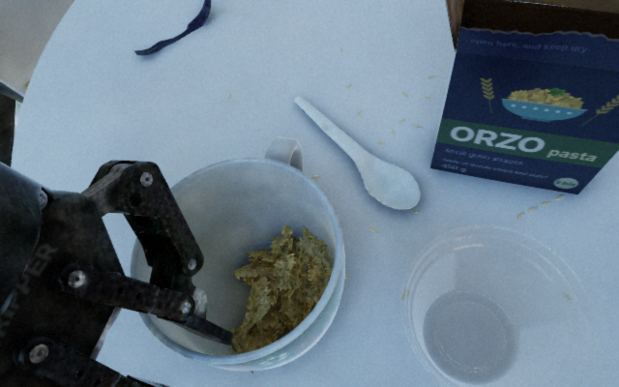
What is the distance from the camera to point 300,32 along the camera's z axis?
0.446m

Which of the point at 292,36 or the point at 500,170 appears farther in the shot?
the point at 292,36

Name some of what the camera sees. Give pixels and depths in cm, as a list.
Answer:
- white spoon (376, 178): 35.8 cm
- clear cup (535, 322): 27.4 cm

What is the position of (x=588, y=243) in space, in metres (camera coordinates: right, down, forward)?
(0.195, 0.035, 0.317)

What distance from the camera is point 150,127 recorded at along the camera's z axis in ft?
1.361

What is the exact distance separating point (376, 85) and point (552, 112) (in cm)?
16.8

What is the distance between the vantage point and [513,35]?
22.4 centimetres

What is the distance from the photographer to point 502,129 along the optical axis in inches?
11.50

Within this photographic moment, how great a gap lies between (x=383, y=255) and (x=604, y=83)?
0.563ft

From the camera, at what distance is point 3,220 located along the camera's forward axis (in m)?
0.125

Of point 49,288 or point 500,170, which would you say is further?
point 500,170

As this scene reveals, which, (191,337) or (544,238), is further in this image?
(544,238)

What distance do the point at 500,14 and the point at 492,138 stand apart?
78 mm

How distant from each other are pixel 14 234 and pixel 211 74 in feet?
1.096

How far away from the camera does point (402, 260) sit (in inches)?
12.91

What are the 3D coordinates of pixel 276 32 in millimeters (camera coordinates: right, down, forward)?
(-33, -160, 451)

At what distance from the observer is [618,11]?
0.243 meters

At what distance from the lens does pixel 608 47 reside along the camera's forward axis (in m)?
0.216
